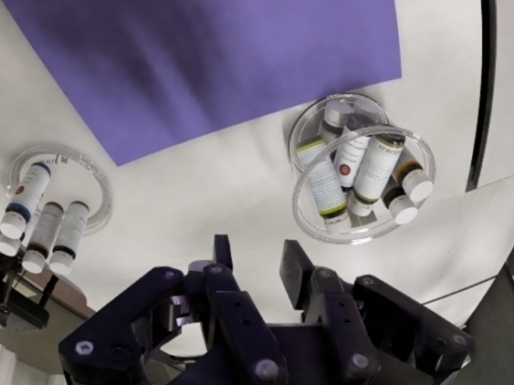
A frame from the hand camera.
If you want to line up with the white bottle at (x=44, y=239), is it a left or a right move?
left

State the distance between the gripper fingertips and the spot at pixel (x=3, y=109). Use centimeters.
24.5 centimeters

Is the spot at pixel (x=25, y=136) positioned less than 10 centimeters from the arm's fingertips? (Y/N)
N

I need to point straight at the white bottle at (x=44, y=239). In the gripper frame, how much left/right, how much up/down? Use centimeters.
18.4 centimeters left; 3.9 centimeters down

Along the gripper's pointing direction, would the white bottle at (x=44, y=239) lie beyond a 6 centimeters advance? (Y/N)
Y

